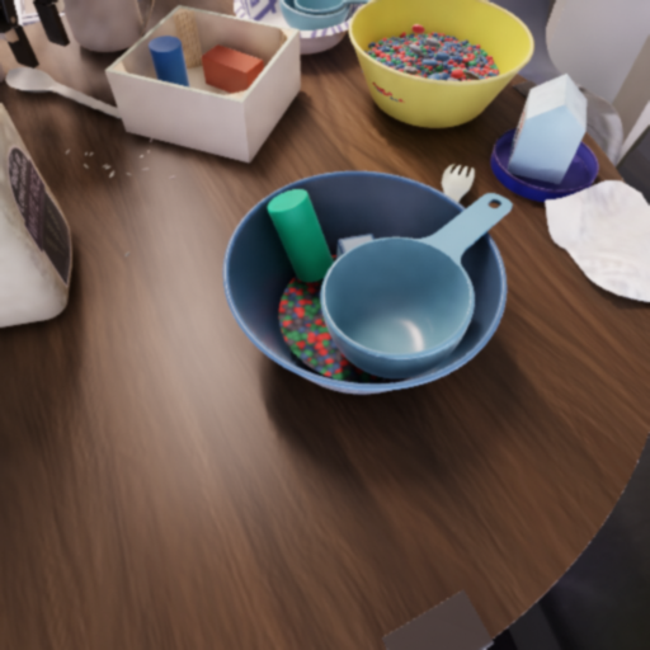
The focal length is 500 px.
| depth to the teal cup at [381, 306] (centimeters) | 34.9 |
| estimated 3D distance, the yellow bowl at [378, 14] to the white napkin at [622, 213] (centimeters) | 31.6 |
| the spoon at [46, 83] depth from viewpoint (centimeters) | 52.3 |
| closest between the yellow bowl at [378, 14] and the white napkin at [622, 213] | white napkin |
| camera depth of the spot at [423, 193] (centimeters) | 35.6 |
